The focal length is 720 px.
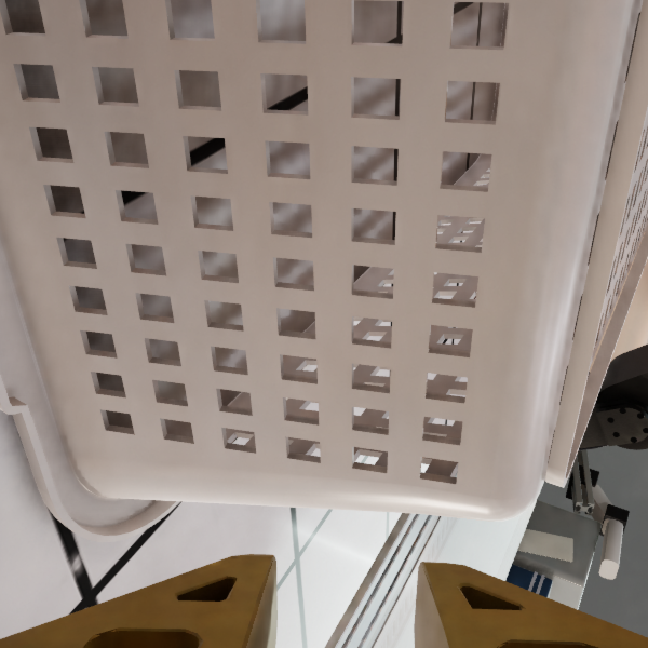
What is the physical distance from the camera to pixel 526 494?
14.4 centimetres

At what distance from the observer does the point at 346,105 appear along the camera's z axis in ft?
0.35

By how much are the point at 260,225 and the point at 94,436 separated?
0.07 m

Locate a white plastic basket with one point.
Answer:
(536, 261)

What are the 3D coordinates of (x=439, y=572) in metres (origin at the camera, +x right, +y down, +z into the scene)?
(0.014, 0.030, 0.085)

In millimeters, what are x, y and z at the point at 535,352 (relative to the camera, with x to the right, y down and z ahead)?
(36, 5, 123)

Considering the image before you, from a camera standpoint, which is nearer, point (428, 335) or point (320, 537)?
point (428, 335)

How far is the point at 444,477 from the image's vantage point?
0.475 ft

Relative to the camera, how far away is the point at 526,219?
0.11 metres

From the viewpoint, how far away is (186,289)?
0.13 meters

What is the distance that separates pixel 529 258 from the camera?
0.371 feet

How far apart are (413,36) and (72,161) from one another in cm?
6.3

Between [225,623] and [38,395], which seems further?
[38,395]

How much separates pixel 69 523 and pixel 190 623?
0.363ft

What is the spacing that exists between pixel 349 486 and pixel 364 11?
173 mm

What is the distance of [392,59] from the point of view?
10.2cm

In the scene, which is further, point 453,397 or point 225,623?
point 453,397

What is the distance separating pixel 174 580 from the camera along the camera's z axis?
81 mm
